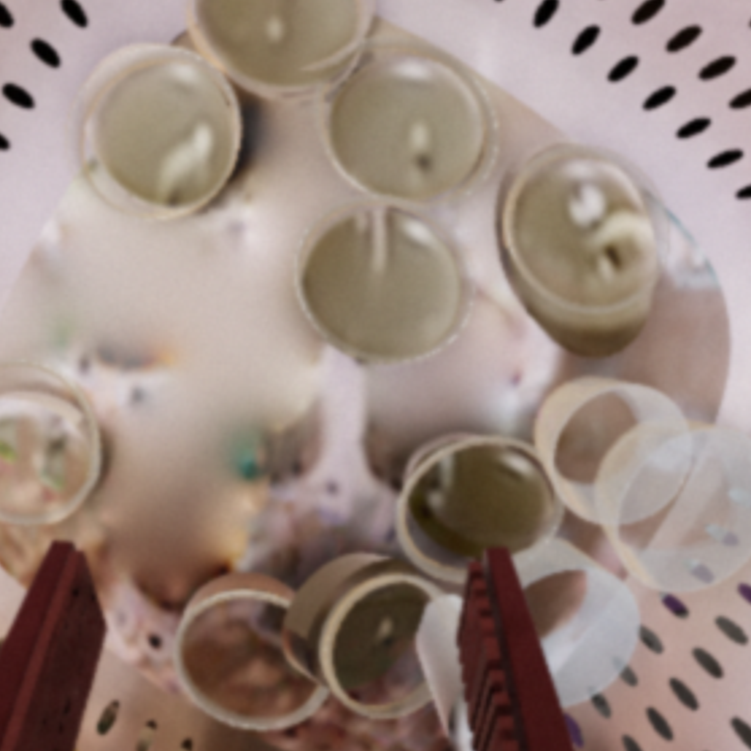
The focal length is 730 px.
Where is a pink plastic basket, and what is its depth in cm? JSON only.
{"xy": [174, 352], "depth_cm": 19.2}
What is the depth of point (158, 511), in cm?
19.8
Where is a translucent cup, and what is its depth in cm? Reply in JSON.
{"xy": [603, 611], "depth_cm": 19.6}
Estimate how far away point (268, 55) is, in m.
0.17
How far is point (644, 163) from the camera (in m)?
0.19
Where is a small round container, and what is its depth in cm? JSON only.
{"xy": [374, 312], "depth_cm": 17.9}
